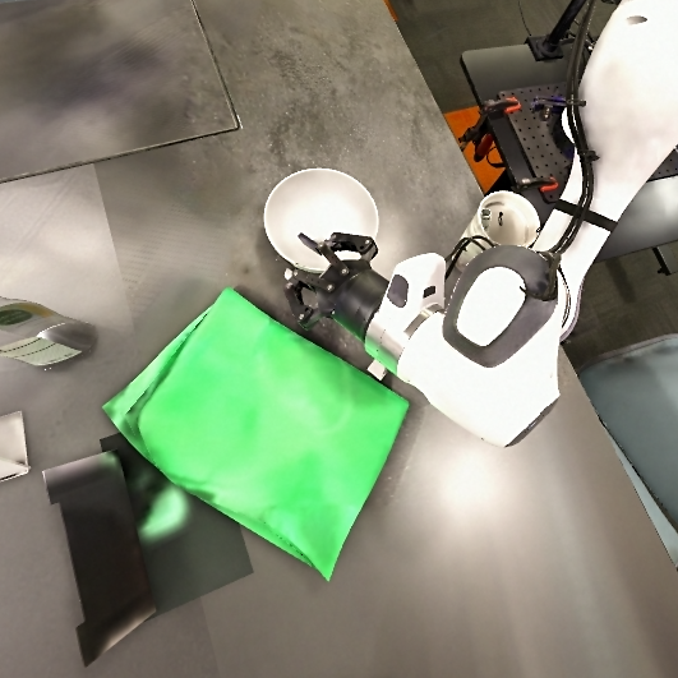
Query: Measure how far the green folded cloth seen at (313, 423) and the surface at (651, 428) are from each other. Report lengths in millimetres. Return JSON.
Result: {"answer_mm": 835}
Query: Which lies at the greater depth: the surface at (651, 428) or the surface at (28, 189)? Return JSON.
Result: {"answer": "surface at (651, 428)"}
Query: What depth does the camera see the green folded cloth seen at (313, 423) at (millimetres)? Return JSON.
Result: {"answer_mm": 589}
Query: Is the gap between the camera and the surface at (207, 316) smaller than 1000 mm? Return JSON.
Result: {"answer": true}
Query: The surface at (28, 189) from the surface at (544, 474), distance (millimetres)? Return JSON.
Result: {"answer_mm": 900}
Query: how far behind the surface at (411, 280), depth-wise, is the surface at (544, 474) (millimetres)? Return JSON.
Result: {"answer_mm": 251}
